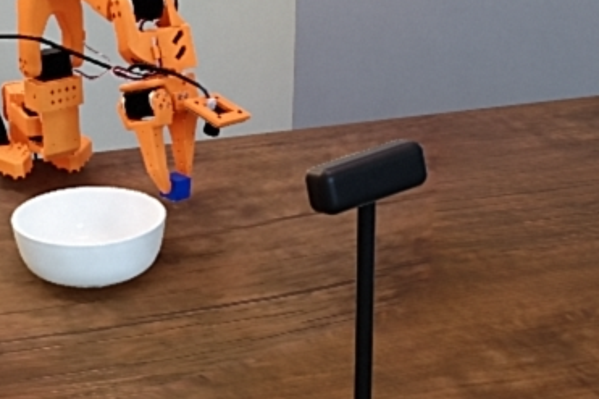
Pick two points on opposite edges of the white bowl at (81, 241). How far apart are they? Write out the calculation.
True span: about 12.8 cm
Edges: (14, 237), (163, 237)
Apparent span = 163 - 14 = 149 px
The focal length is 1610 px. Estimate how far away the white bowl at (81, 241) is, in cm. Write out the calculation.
Distance from the camera = focal length * true span / apparent span = 1610 * 12.8 / 149 = 138.3 cm
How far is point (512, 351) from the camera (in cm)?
129.4
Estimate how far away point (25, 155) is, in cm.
161.9
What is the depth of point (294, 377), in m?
1.253
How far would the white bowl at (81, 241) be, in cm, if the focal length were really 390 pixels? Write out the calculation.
Distance from the camera = focal length * true span / apparent span = 390 * 12.8 / 149 = 33.5 cm
